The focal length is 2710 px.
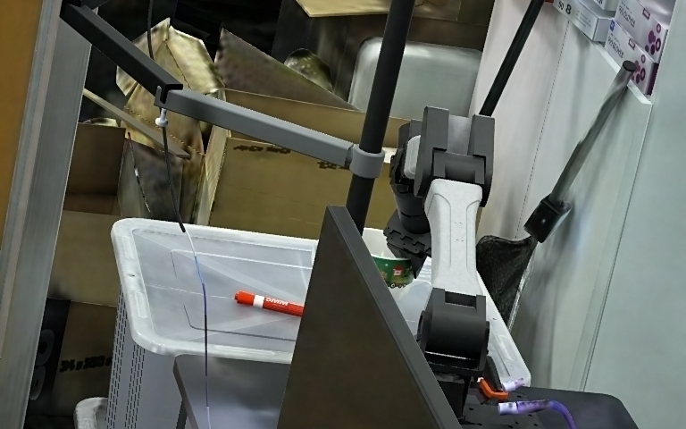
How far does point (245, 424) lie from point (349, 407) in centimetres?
62.4

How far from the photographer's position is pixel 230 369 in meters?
3.40

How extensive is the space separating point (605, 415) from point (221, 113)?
82.6cm

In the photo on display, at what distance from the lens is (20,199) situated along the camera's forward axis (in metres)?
4.06

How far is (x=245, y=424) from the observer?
3.27 metres

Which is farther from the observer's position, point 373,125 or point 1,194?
point 1,194

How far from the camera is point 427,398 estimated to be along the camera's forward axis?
2.44m

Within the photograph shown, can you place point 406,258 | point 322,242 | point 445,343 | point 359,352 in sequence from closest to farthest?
point 359,352 < point 322,242 < point 445,343 < point 406,258

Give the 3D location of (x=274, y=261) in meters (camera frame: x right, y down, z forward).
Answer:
(-0.103, 0.071, 4.107)

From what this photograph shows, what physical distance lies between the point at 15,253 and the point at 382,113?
1301 mm

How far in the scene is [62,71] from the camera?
12.922 ft

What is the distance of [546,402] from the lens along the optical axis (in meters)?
3.31

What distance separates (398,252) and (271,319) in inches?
8.26

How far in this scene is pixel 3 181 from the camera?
4.08m

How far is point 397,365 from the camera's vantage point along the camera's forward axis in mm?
2529

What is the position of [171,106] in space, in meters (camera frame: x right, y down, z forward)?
(-0.186, -0.117, 2.948)

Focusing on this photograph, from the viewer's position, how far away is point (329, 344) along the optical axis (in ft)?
9.04

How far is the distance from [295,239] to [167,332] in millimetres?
444

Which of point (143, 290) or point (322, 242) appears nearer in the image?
point (322, 242)

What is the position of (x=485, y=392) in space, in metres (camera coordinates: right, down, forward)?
(0.181, 0.227, 3.453)

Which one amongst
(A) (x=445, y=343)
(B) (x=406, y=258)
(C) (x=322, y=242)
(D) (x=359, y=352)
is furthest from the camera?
(B) (x=406, y=258)

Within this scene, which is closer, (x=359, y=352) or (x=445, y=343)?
(x=359, y=352)

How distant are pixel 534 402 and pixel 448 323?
6.00 inches
